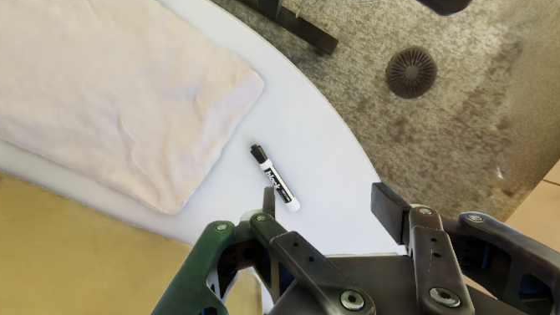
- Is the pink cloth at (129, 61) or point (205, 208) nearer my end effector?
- Point (205, 208)
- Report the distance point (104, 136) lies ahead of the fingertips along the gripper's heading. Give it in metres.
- 0.190 m
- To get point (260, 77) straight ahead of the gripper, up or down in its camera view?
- Up
